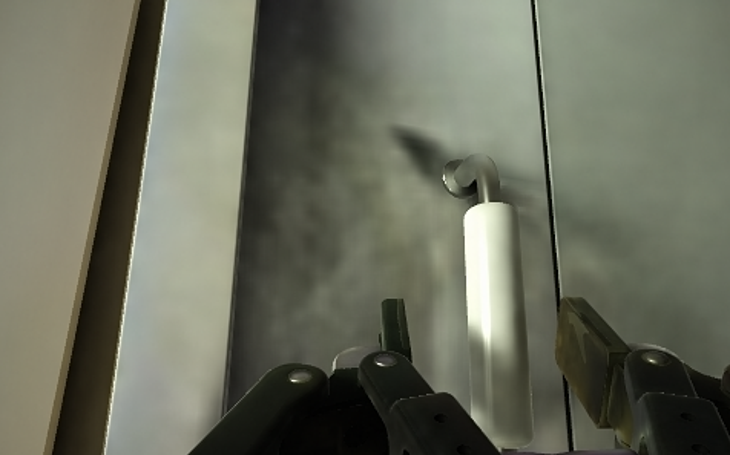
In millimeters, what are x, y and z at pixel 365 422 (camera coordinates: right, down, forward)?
(0, 42, 119)

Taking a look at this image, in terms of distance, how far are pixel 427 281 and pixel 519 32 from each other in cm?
12.6

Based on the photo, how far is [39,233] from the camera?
299mm

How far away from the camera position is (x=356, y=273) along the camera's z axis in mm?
193

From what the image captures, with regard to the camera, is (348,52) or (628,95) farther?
(628,95)

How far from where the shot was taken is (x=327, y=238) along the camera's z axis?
194 millimetres

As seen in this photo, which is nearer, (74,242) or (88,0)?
(74,242)

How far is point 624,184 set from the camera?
0.244 m

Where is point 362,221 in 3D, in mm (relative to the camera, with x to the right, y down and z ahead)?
(-1, -2, 200)

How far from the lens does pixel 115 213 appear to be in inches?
13.33

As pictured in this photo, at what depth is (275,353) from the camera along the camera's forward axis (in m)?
0.176

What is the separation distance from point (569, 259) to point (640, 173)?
2.37 inches

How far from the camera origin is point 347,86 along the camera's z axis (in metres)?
0.216

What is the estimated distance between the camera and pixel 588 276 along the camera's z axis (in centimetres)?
22.2

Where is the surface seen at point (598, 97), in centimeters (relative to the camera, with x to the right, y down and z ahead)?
(10.5, -5.8, 25.5)

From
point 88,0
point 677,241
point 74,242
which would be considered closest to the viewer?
point 677,241

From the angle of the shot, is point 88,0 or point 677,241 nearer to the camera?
point 677,241

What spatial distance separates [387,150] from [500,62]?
7.2cm

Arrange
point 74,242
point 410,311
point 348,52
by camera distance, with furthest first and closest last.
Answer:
point 74,242, point 348,52, point 410,311

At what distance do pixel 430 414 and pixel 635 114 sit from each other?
217 millimetres

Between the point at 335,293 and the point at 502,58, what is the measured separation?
0.426 feet

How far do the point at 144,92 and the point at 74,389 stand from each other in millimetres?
200

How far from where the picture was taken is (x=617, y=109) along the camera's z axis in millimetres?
256
